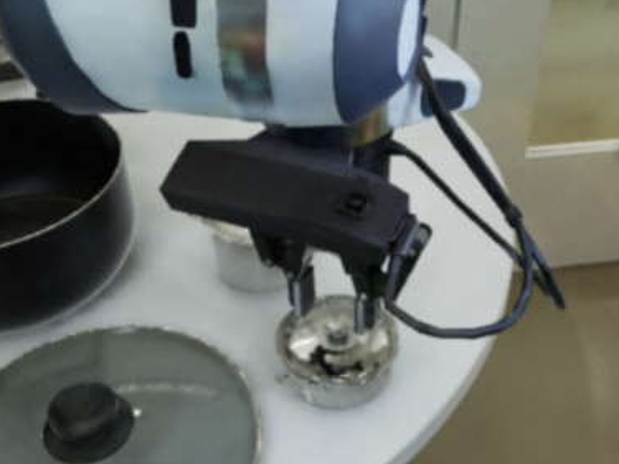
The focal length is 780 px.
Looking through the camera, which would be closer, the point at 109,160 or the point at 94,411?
the point at 94,411

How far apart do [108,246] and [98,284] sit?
36 millimetres

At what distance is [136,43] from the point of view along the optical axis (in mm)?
322

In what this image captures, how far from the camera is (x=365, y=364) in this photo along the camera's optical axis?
1.942ft

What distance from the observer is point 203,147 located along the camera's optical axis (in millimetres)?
440

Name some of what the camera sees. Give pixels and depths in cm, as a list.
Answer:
- small steel pot (372, 390): 60.2 cm

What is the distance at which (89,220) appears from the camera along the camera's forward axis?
65.6 cm

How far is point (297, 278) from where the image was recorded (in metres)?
0.561

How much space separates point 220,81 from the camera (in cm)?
32.6

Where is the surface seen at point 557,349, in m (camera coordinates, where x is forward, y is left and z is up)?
(1.603, -0.517, -0.245)

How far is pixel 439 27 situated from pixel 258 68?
113.6 cm

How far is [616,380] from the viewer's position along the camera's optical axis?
5.019ft

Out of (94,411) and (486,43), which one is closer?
(94,411)

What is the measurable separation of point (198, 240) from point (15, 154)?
0.219 meters

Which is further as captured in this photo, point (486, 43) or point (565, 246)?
point (565, 246)

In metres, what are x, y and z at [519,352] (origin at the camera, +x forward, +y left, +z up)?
(1.602, -0.436, -0.251)

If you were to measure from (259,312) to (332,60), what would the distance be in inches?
16.43

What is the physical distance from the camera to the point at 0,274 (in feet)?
2.052
